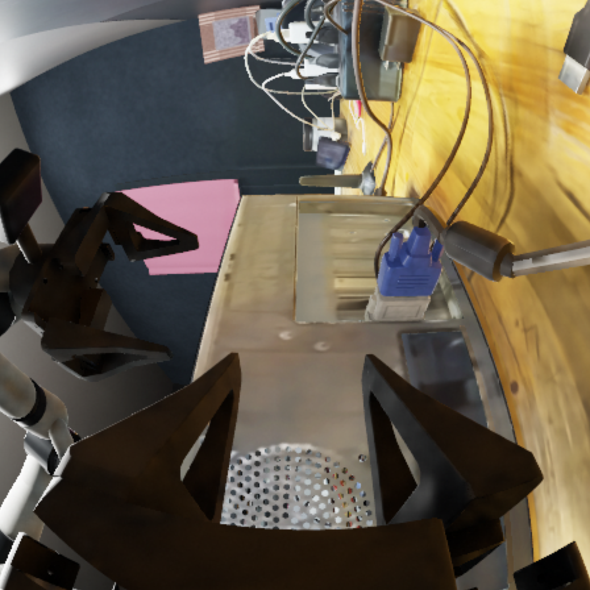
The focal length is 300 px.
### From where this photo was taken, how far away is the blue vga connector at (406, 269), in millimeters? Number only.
148

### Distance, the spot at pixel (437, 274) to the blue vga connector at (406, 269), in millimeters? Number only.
20

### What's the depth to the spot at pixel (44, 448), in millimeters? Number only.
283

